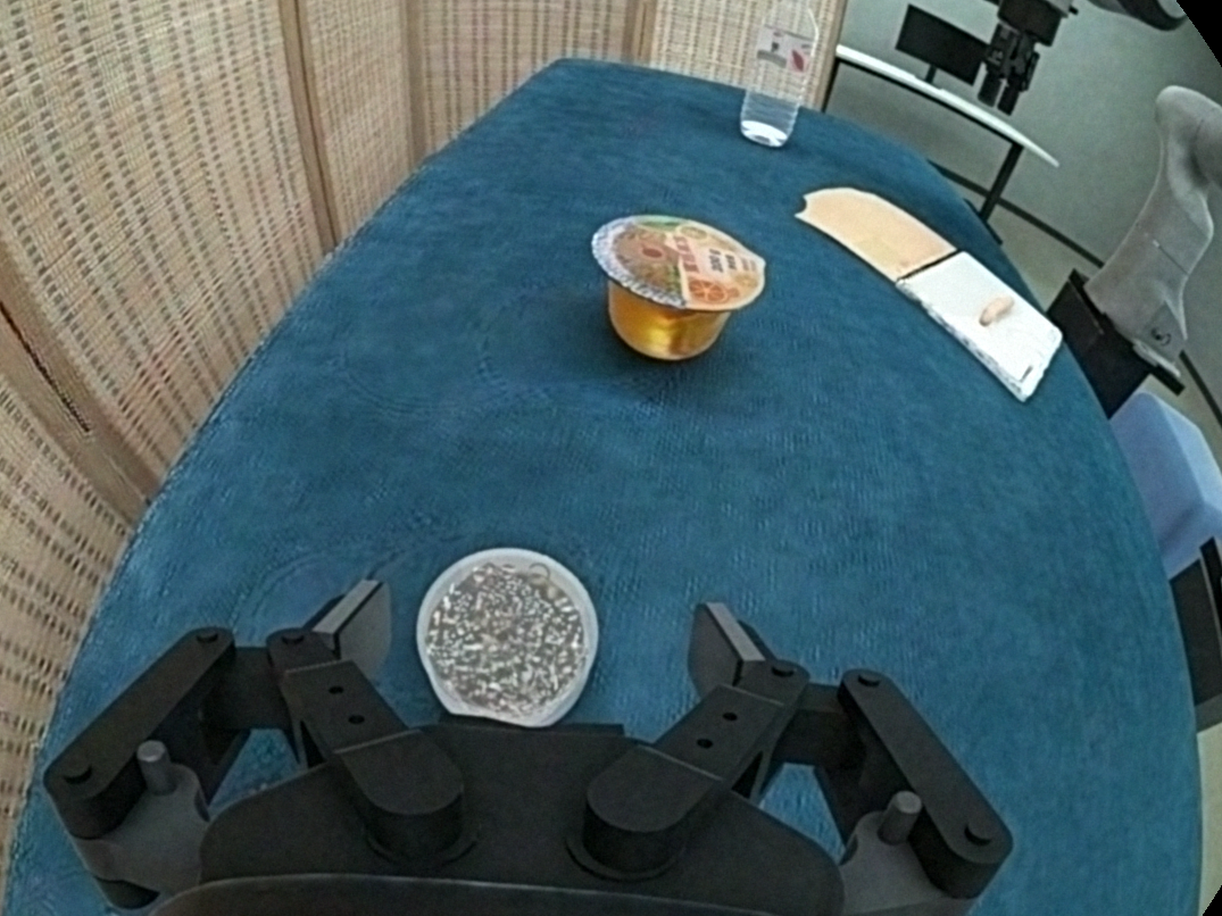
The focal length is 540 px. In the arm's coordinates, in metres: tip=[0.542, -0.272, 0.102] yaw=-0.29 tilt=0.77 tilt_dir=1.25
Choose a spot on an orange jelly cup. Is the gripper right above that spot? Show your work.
Orange jelly cup: at (671, 315)
Where the gripper would land: (538, 636)
Error right in the picture ≈ 0.054 m
Error up in the picture ≈ 0.158 m
Picture right, in the arm's axes = (cos(yaw), sin(yaw)) = (cos(-0.29), sin(-0.29)) = (0.958, -0.286)
Picture up, in the arm's axes = (-sin(yaw), cos(yaw)) = (0.286, 0.958)
Move = error right * picture right + error up * picture up = 0.054 * (0.958, -0.286) + 0.158 * (0.286, 0.958) = (0.097, 0.136) m
New position = tip + move = (0.542, -0.272) + (0.097, 0.136) = (0.639, -0.136) m
Distance to move = sqrt(0.097^2 + 0.136^2) = 0.167 m
Lined up (within 0.02 m)? 0.167 >= 0.02, so no
